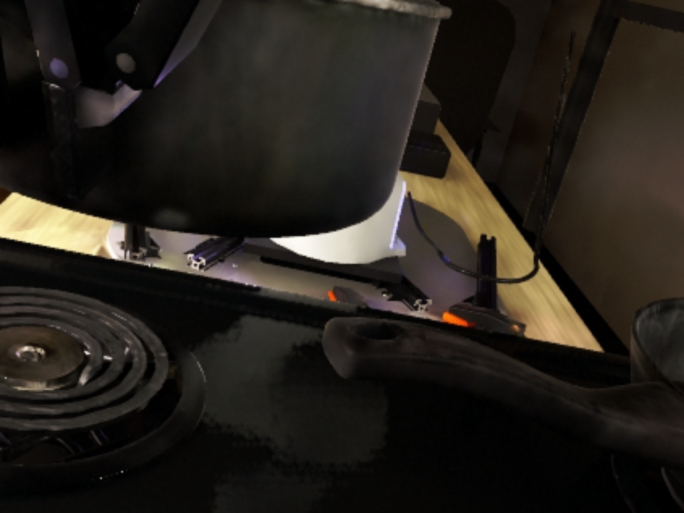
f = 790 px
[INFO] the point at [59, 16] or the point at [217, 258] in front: the point at [59, 16]
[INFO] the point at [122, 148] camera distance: 232 mm
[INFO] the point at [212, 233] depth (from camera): 254 mm
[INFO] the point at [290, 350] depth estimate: 498 mm
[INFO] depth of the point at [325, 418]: 437 mm
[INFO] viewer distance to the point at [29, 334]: 418 mm
